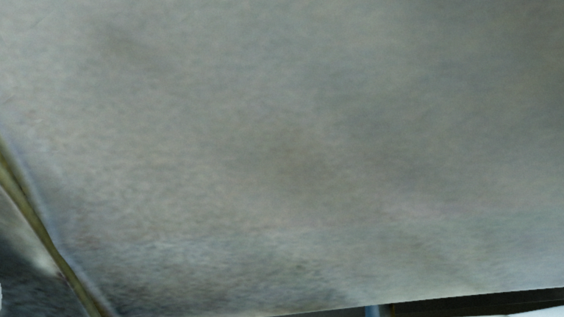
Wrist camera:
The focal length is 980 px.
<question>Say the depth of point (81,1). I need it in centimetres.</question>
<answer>9.2 cm</answer>
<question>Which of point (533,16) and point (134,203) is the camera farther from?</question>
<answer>point (134,203)</answer>
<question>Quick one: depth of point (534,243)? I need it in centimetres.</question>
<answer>12.7 cm</answer>
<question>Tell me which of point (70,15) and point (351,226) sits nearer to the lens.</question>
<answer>point (70,15)</answer>
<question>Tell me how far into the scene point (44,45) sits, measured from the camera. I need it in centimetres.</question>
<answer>9.6 cm</answer>
